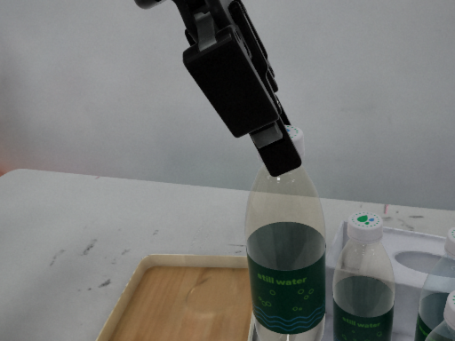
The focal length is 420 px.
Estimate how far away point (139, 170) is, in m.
1.137
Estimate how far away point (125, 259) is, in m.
0.694
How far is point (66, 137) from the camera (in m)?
1.182
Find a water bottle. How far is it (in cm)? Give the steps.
Location: (369, 294)
Endpoints: (332, 288), (395, 288)
Apparent size = 395 - 332 = 63 px
True size ≈ 6.0 cm
Distance = focal length * true size / apparent size = 420 * 6.0 / 63 = 40.0 cm
